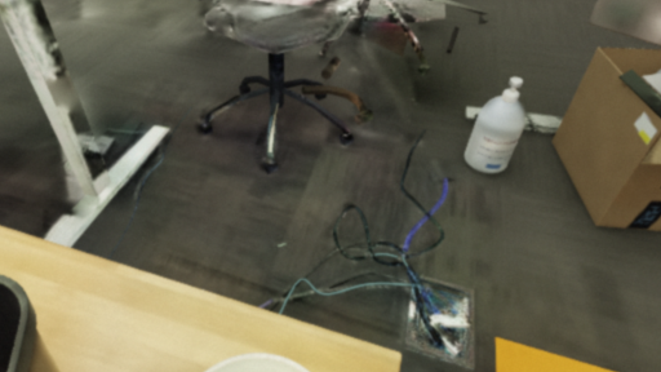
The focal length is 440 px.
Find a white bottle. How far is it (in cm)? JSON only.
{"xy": [498, 116], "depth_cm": 142.6}
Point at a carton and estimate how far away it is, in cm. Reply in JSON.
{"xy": [651, 107], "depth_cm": 116.7}
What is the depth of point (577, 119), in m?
1.519
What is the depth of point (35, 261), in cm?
43.9
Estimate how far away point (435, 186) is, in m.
1.520
